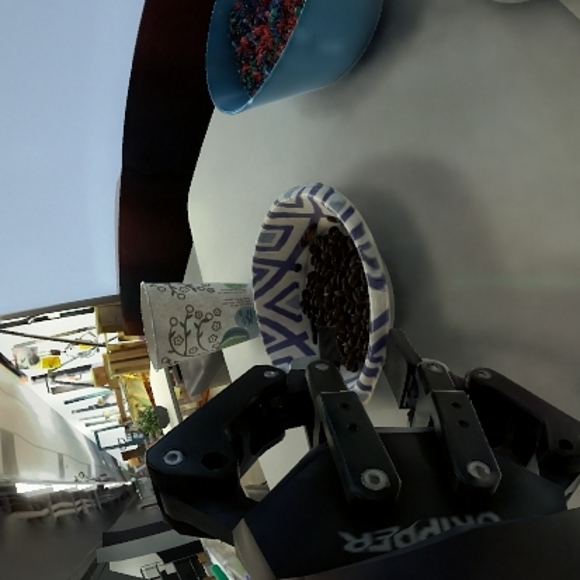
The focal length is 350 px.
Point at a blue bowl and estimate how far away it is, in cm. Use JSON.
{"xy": [332, 0], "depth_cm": 13.0}
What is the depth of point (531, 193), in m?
0.125
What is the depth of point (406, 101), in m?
0.170
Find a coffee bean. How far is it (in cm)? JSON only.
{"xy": [332, 298], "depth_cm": 24.6}
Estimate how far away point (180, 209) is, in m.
1.270
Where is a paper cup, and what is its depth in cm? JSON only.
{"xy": [197, 332], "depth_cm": 30.3}
